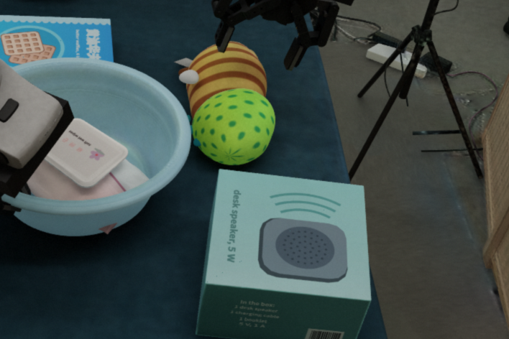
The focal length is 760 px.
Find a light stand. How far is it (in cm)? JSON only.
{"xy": [418, 34], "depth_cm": 186.8}
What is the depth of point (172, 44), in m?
1.14
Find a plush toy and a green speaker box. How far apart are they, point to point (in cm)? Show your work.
Plush toy: at (236, 74), depth ~ 97.9 cm
Green speaker box: at (280, 259), depth ~ 76.2 cm
Difference across the image ~ 22.7 cm
Depth difference = 97.9 - 76.2 = 21.7 cm
Distance = sqrt(difference across the image**2 + depth difference**2) = sqrt(22.7**2 + 21.7**2) = 31.4 cm
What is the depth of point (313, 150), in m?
1.02
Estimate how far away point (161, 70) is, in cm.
109.3
